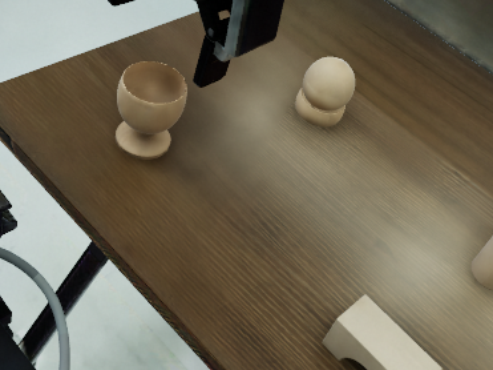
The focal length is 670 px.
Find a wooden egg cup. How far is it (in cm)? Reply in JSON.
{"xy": [149, 93], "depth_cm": 48.7}
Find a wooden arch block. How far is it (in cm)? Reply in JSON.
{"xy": [354, 338], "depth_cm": 39.1}
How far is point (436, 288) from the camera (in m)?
0.471
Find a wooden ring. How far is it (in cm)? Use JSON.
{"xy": [327, 120], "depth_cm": 55.9}
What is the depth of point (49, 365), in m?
1.067
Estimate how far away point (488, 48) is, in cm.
70.9
